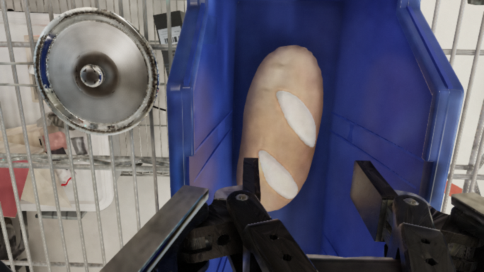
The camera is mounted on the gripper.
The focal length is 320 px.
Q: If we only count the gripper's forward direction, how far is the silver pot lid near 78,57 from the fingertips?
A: 9.7 centimetres
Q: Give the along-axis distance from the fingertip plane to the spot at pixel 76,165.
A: 12.7 centimetres
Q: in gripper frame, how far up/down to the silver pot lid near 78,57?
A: up: 4.9 centimetres
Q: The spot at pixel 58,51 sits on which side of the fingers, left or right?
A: left
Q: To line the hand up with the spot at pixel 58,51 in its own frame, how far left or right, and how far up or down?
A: left: 17.7 centimetres and up: 5.3 centimetres
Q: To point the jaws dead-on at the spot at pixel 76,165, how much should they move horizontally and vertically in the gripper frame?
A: left: 19.7 centimetres and down: 5.7 centimetres
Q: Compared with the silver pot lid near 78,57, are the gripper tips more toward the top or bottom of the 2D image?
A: bottom
